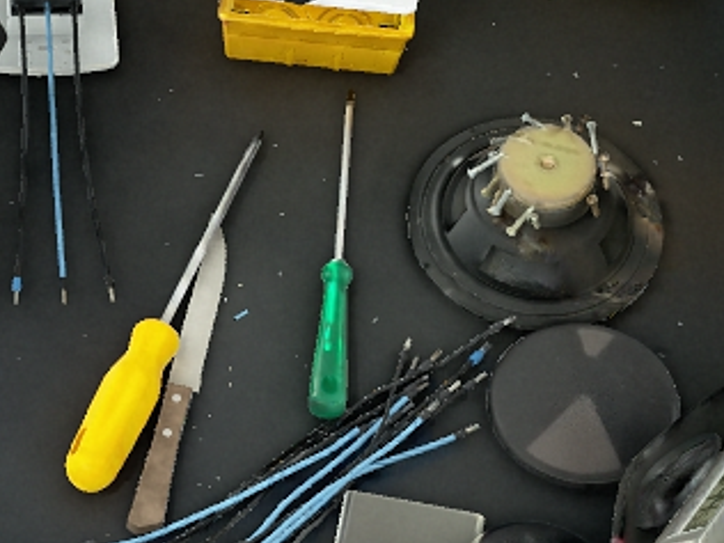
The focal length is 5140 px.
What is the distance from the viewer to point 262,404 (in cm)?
281.4

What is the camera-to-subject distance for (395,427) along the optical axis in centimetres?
280.7

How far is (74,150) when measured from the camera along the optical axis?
2.899 metres

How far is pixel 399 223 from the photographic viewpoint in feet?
9.484

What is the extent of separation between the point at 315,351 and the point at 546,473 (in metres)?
0.147

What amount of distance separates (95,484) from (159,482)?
37mm

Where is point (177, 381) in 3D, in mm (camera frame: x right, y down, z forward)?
(-101, 60, 2811)

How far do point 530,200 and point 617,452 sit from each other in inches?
5.80

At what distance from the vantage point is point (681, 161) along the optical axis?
2932 millimetres

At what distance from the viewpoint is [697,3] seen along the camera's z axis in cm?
299.7

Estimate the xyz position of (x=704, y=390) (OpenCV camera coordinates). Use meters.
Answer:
(0.189, 0.066, 2.846)

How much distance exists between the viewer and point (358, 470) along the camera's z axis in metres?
2.781

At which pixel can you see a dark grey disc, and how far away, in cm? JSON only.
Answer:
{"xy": [567, 434], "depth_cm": 281.2}

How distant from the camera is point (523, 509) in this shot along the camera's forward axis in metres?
2.791

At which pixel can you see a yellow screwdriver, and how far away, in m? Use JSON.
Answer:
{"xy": [143, 365], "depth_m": 2.788}

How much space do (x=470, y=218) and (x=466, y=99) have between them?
104 millimetres
